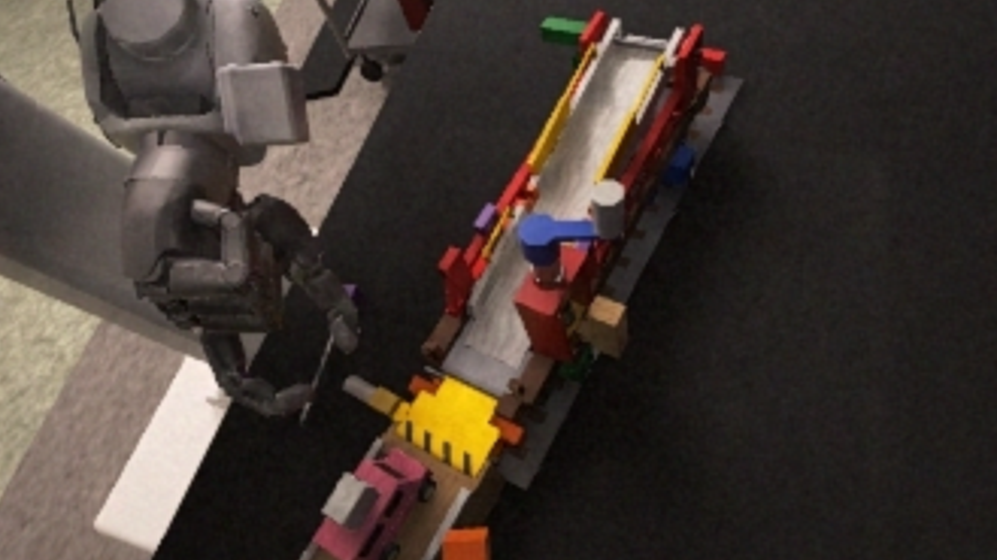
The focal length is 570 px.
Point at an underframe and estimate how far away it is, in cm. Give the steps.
Location: (531, 392)
Endpoints: (430, 333), (545, 397)
Size in the image = √((545 - 430)² + (397 - 333)²) = 132 px
True size ≈ 9.3 cm
Depth = focal length × true size / size in the image = 570 × 9.3 / 132 = 40.2 cm
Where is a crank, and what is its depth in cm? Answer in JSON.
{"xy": [540, 252], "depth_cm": 28.0}
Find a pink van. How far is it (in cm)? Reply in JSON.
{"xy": [407, 482], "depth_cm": 33.2}
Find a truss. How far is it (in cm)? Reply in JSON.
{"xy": [459, 276], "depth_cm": 38.4}
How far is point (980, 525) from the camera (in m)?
0.33
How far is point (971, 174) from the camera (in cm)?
43.2
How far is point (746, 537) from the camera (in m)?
0.35
